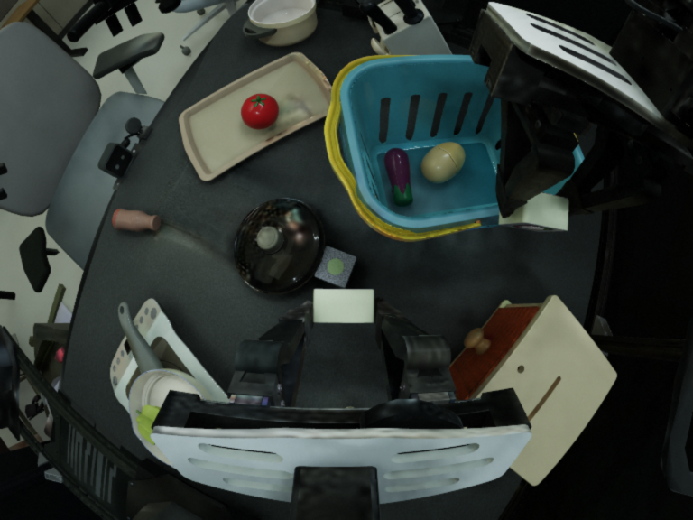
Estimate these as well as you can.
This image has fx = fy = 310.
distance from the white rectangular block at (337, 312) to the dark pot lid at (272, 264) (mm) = 167
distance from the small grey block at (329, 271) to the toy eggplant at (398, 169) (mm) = 141
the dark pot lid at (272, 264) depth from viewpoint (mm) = 330
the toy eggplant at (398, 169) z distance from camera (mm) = 340
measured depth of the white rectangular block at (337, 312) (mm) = 184
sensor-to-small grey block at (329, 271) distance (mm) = 334
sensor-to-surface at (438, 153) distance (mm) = 331
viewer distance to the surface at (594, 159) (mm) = 136
